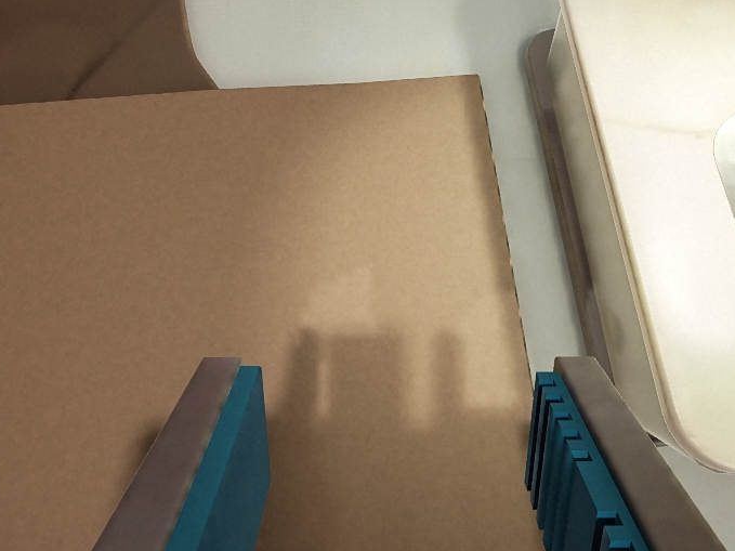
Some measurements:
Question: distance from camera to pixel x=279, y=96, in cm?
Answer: Looking through the camera, pixel x=279, y=96 is about 27.7 cm away.

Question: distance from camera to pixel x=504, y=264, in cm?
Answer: Looking through the camera, pixel x=504, y=264 is about 25.1 cm away.

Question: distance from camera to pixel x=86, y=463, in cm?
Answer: Looking through the camera, pixel x=86, y=463 is about 22.5 cm away.

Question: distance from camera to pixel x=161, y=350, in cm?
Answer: Looking through the camera, pixel x=161, y=350 is about 23.9 cm away.

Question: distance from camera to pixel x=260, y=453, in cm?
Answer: Looking through the camera, pixel x=260, y=453 is about 9.1 cm away.

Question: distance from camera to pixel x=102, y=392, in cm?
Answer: Looking through the camera, pixel x=102, y=392 is about 23.4 cm away.

